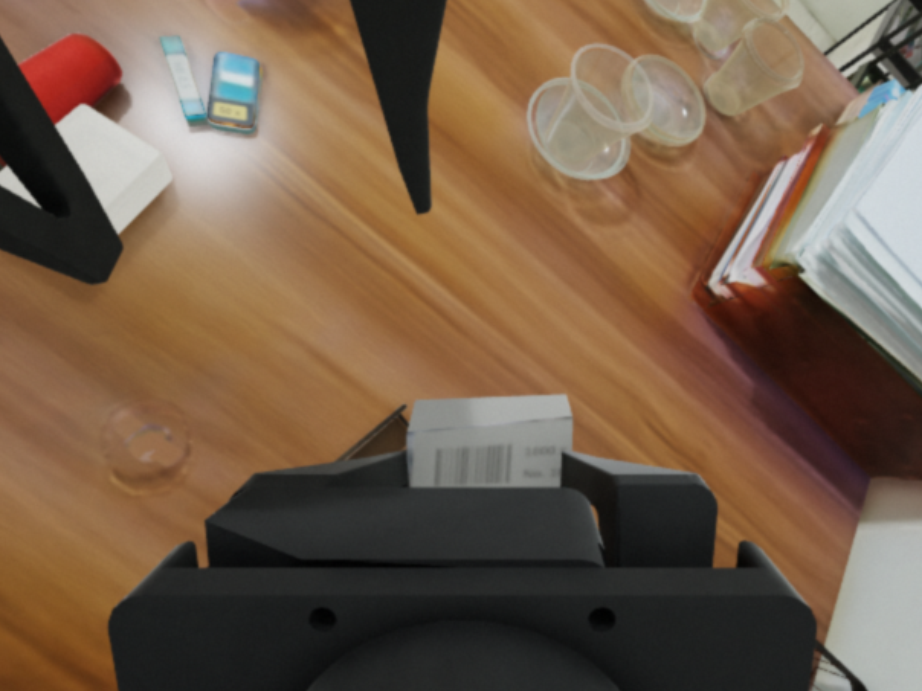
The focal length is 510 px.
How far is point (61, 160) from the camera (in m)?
0.112
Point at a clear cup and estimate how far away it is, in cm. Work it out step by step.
Location: (620, 101)
Endpoints: (563, 95), (648, 125)
Size in the image = √((648 − 563)² + (125 − 95)²) = 90 px
Actual size ≈ 8.7 cm
Depth = focal length × actual size ÷ size in the image = 510 × 8.7 ÷ 90 = 49.3 cm
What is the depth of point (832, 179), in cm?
49.5
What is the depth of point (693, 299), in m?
0.574
